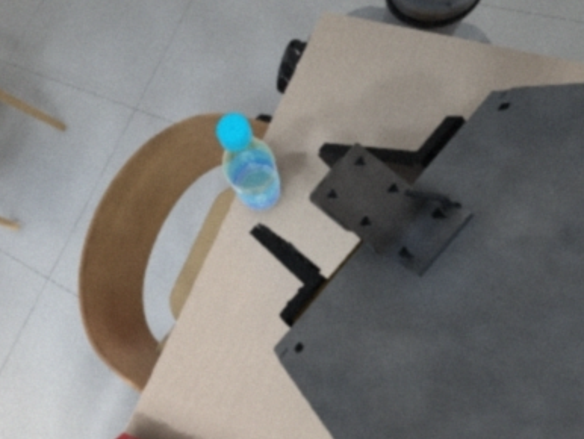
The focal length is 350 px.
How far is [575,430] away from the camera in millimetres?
91

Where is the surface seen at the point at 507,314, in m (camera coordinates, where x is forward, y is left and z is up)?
(0.111, -0.052, -0.025)

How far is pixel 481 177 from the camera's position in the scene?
14.4cm

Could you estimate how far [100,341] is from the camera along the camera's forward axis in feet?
1.669

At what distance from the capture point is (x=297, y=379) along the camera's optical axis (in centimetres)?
13.5

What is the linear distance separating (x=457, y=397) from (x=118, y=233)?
0.590 metres

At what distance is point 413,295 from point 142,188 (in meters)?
0.565

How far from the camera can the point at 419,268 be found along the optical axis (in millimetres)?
132

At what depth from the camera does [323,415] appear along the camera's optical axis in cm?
12.1

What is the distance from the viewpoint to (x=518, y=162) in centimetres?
13.9

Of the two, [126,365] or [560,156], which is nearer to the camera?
[560,156]

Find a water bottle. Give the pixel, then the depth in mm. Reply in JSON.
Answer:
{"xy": [250, 168], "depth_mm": 355}

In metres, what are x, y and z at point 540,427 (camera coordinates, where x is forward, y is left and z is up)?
(0.094, -0.050, -0.045)

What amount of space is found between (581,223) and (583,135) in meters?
0.033

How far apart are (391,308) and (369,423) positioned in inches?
1.44

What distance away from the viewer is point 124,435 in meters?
0.429
